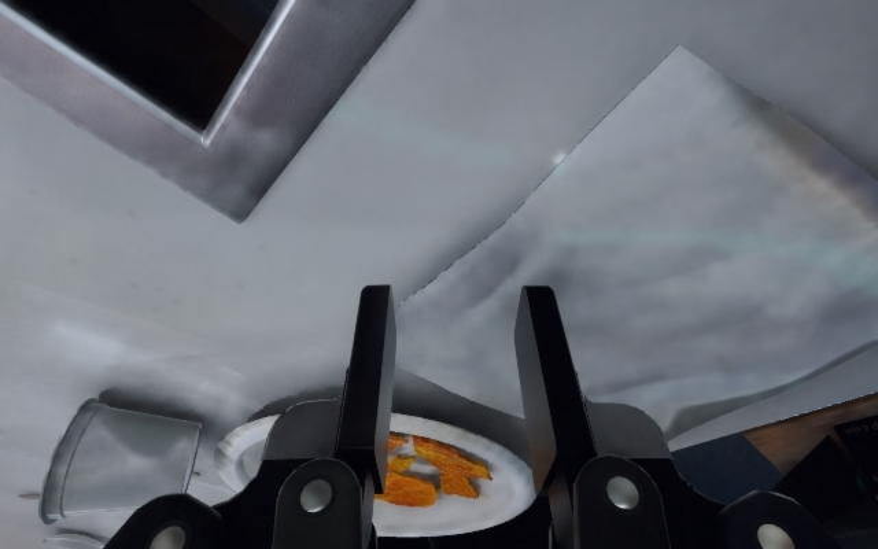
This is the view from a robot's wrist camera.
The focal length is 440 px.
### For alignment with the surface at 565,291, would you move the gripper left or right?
right

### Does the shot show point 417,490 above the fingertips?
no

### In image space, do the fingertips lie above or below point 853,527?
above

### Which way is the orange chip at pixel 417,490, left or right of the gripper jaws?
left

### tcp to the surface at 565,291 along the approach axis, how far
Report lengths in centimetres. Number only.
1.8

